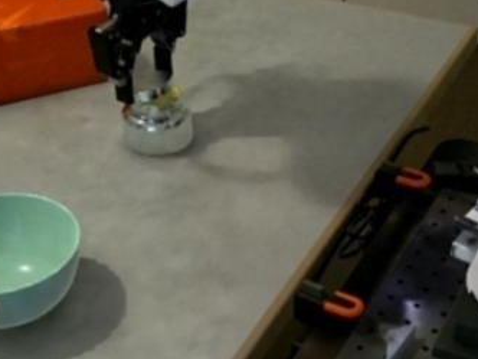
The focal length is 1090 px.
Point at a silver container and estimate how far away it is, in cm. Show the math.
Location: (164, 120)
Endpoints: (122, 139), (191, 113)
Size in the image = √((191 − 122)² + (139 − 113)²) = 74 px
Actual size ≈ 8.6 cm
Depth = focal length × actual size / size in the image = 1090 × 8.6 / 74 = 126.7 cm
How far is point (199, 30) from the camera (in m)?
1.510
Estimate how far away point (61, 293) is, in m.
0.979
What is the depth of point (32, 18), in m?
1.326
